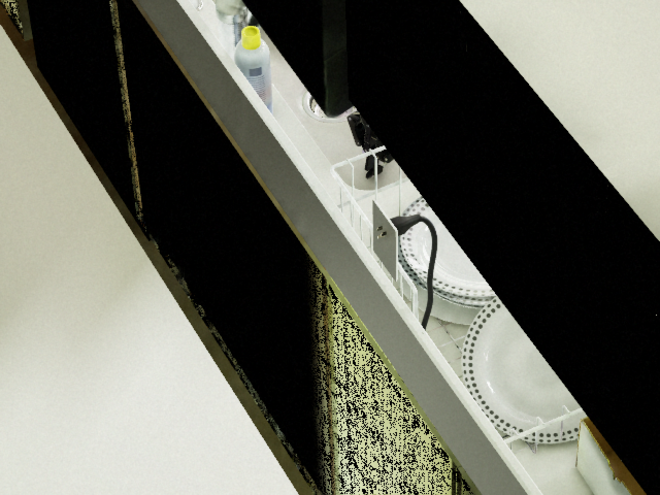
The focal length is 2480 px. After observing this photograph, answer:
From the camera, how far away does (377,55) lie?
11.509 feet

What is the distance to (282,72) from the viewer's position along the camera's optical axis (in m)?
4.622

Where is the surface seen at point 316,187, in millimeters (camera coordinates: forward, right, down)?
(4013, -23, -98)

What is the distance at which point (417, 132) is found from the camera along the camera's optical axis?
3.477 meters

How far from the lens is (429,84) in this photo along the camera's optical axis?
3.364 meters

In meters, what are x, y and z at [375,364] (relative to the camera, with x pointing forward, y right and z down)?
(4.085, 0.076, 0.193)

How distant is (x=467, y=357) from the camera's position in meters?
3.884

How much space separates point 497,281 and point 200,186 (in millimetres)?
1350

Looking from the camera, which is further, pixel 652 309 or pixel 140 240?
pixel 140 240

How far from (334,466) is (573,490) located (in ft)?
2.710

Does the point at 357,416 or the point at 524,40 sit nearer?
the point at 524,40

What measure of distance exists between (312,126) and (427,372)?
2.782 feet

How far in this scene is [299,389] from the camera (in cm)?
457.4

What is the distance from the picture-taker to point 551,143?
3056 millimetres

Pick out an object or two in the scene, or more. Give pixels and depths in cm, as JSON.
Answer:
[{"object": "black power cord", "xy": [432, 254], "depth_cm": 381.3}]

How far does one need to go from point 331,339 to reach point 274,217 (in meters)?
0.234

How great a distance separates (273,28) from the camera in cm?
389.6

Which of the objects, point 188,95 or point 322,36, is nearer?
point 322,36
